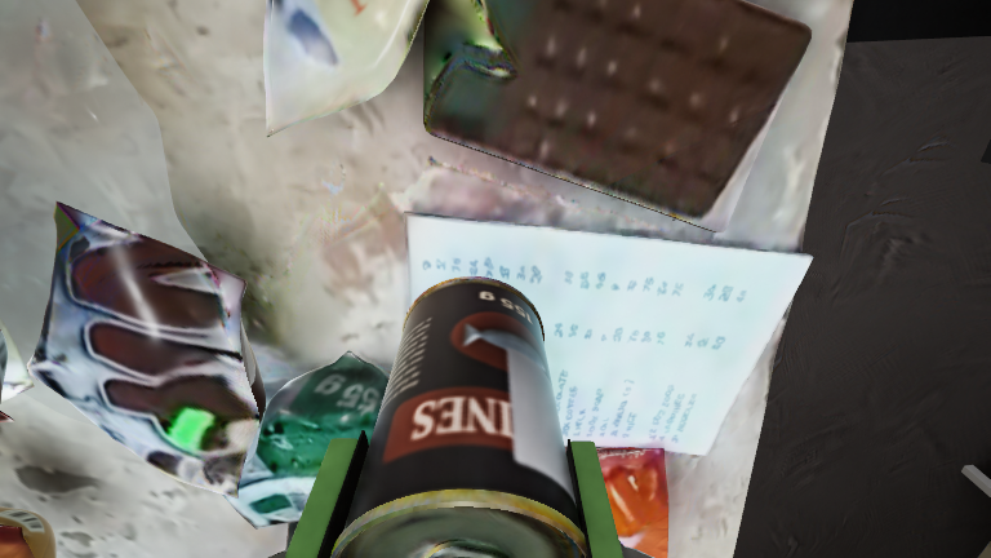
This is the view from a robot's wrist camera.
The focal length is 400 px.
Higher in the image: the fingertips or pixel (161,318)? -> pixel (161,318)
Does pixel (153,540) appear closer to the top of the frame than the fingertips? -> no
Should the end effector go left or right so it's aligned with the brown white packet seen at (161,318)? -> left
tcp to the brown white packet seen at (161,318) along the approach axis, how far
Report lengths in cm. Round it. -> ~6 cm
